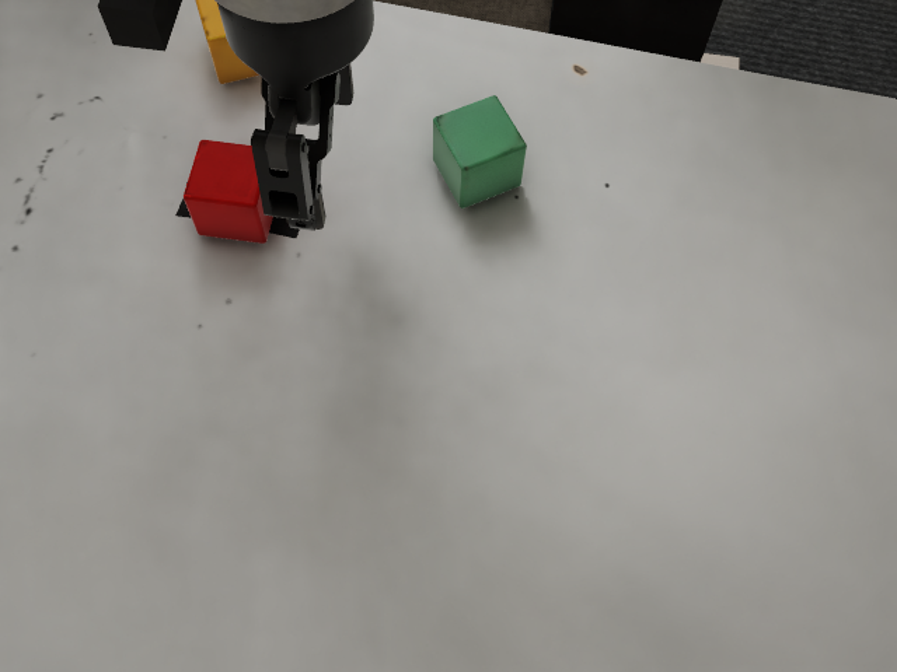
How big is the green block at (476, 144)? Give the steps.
Actual size ≈ 6.4 cm
Opposite edges: (461, 106), (496, 194)
Size in pixels = √((496 − 461)² + (194 − 106)²) = 95 px
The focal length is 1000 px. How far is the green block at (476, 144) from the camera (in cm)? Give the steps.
Distance from the camera = focal length × actual size / size in pixels = 1000 × 6.4 / 95 = 67.4 cm
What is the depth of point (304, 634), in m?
0.563
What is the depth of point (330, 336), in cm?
64.4
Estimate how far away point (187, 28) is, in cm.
75.2
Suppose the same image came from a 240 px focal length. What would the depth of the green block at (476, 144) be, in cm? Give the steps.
Distance from the camera = focal length × actual size / size in pixels = 240 × 6.4 / 95 = 16.2 cm
